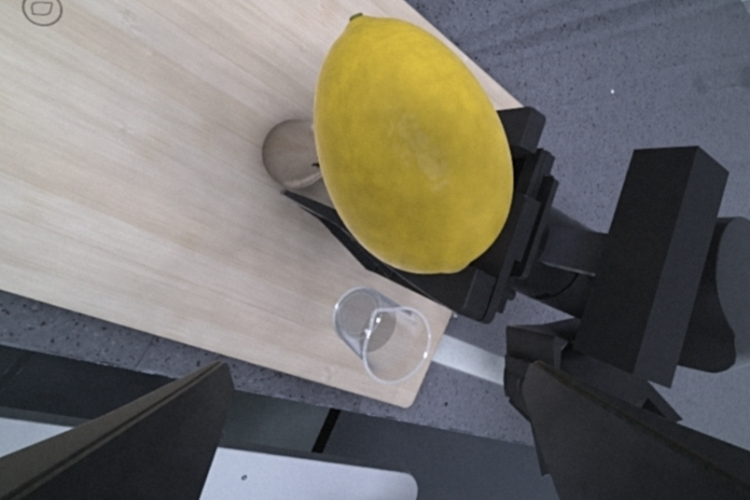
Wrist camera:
Quick one: depth of the yellow lemon?
approximately 11.9cm
Quick one: depth of the clear glass beaker?
approximately 29.4cm
Hey, how wide's the clear glass beaker?
approximately 4.5cm
Looking at this picture, how long is the yellow lemon?
approximately 8.9cm
Please work out how wide the yellow lemon is.
approximately 5.9cm
Let me know the length of the clear glass beaker.
approximately 7.1cm
Distance of the clear glass beaker at pixel (x=398, y=337) relative to the yellow lemon at pixel (x=399, y=125)?
approximately 21.3cm
